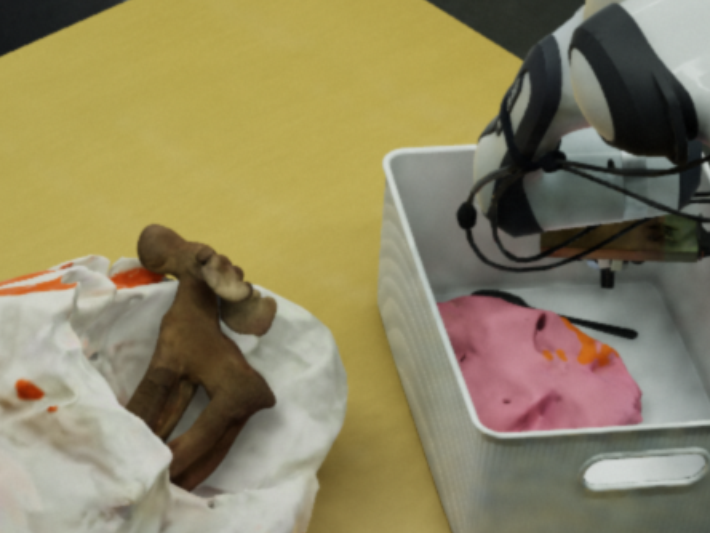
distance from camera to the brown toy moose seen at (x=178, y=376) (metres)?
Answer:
The depth is 2.41 m.
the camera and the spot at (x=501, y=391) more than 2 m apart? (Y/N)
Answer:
Y
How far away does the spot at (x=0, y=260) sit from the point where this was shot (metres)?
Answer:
2.71 m or so.
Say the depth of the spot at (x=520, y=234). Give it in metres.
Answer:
Depth: 2.44 m.
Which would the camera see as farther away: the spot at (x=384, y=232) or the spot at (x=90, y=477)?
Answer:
It would be the spot at (x=384, y=232).
